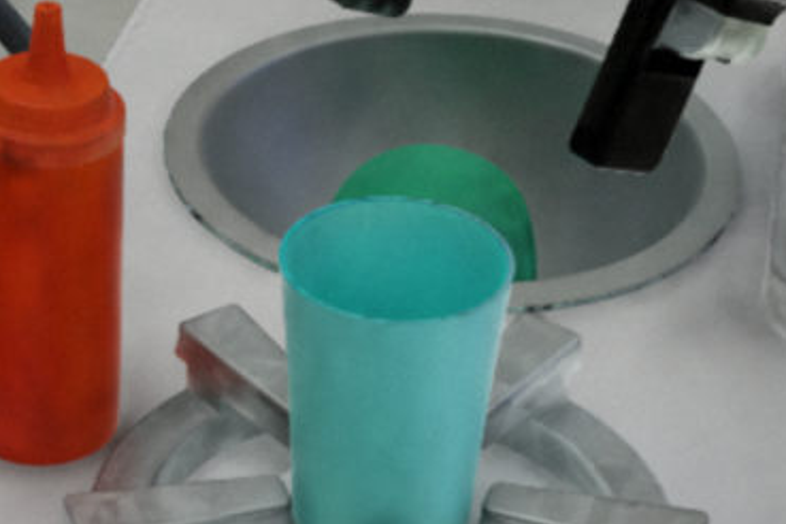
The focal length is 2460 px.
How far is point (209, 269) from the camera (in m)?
0.650
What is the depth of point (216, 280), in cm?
64.6
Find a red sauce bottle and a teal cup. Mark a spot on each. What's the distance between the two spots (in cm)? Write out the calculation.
Red sauce bottle: at (35, 267), depth ≈ 54.5 cm
Teal cup: at (367, 288), depth ≈ 53.9 cm
Gap across the image ≈ 7.4 cm
Depth gap = 54.5 - 53.9 = 0.6 cm
Total distance = √(gap across the image² + depth gap²) = √(7.4² + 0.6²) = 7.4 cm
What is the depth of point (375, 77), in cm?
76.7
